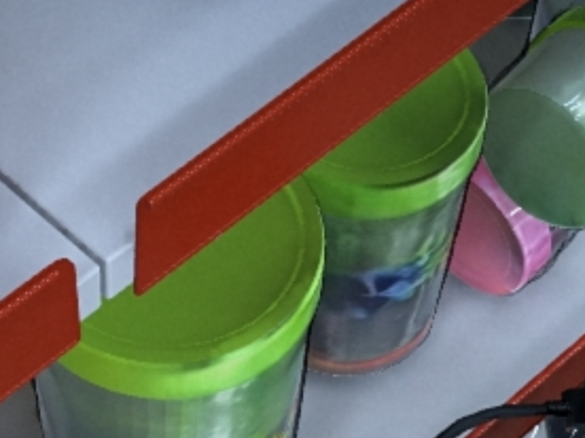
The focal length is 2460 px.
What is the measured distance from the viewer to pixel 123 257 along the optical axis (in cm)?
77.4

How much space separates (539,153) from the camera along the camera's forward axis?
1.102 metres

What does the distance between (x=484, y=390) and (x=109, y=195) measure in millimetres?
424

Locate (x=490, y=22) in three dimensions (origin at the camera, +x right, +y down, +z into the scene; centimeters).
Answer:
(7.0, -6.9, 87.0)

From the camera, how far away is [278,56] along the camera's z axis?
0.823 m

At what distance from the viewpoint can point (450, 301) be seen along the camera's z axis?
120.1 centimetres

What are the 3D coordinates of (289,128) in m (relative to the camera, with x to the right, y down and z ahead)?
(-0.001, -0.030, 0.802)

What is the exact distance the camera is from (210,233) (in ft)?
2.645

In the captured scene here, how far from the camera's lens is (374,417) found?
1158 mm

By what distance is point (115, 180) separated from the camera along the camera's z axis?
2.583 feet

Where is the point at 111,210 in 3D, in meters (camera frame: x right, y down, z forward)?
(-0.057, -0.003, 0.780)

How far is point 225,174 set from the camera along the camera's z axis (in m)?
0.788

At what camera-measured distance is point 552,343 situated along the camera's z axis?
1188mm
